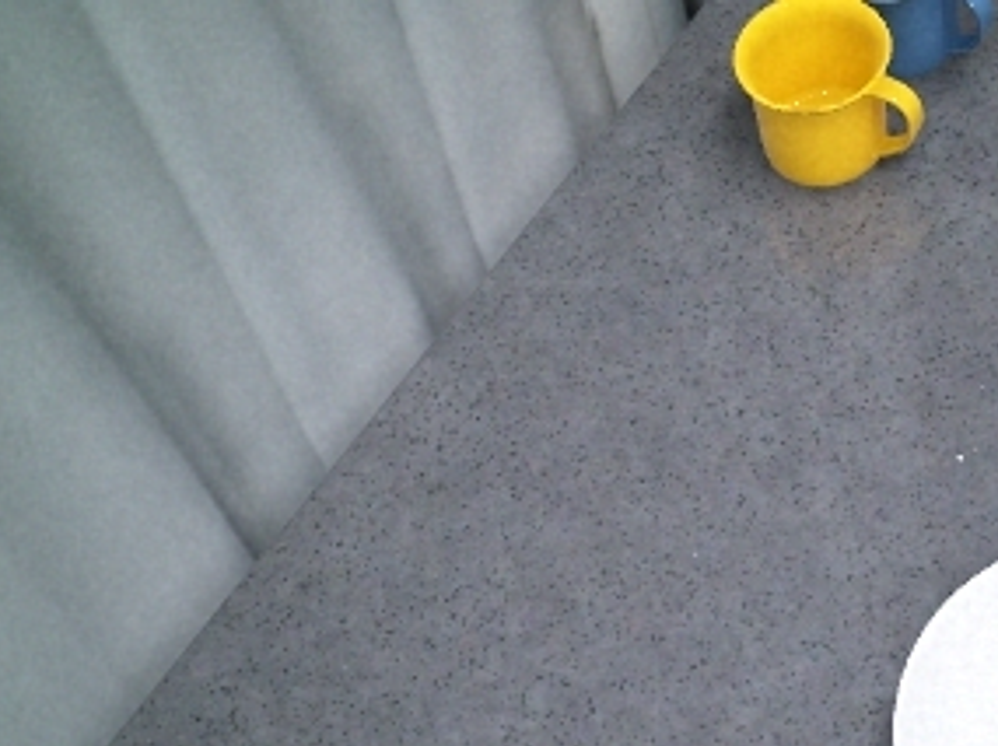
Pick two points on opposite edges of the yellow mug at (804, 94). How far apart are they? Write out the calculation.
True size ≈ 7.1 cm
Edges: (756, 116), (889, 57)
Apparent size = √((889 - 756)² + (116 - 57)²) = 145 px
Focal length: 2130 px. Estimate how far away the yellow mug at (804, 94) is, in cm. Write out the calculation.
Distance = focal length · true size / apparent size = 2130 · 7.1 / 145 = 104.3 cm
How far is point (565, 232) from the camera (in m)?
1.078
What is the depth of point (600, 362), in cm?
103.4
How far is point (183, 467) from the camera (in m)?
0.970
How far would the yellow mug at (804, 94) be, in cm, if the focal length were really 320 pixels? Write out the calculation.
Distance = focal length · true size / apparent size = 320 · 7.1 / 145 = 15.7 cm
